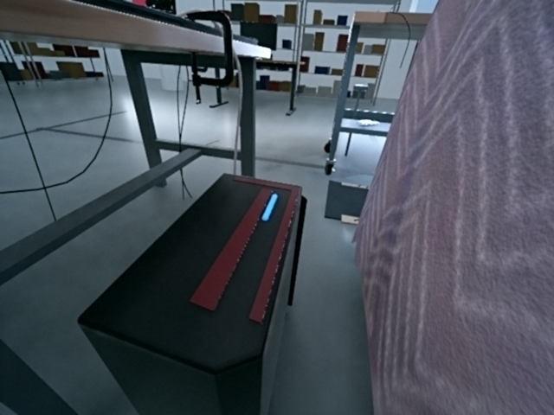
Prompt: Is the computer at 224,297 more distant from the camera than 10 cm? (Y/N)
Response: Y

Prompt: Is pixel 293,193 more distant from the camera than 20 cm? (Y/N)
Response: Y

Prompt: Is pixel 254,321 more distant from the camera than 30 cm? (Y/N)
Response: N

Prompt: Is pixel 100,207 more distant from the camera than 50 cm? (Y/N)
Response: Y

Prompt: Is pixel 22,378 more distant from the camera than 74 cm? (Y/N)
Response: N

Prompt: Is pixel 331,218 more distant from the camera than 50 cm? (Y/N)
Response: Y

